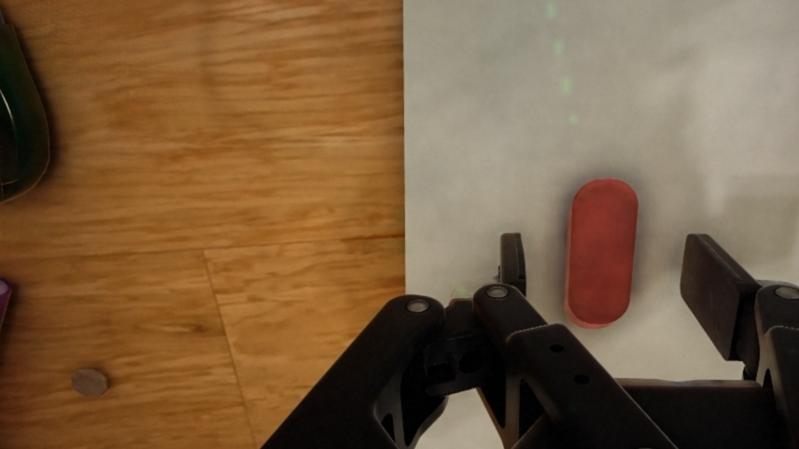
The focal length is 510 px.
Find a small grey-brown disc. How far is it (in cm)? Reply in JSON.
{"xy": [94, 379], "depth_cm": 24.2}
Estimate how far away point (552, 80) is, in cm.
16.2
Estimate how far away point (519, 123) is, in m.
0.167
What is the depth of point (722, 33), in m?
0.155
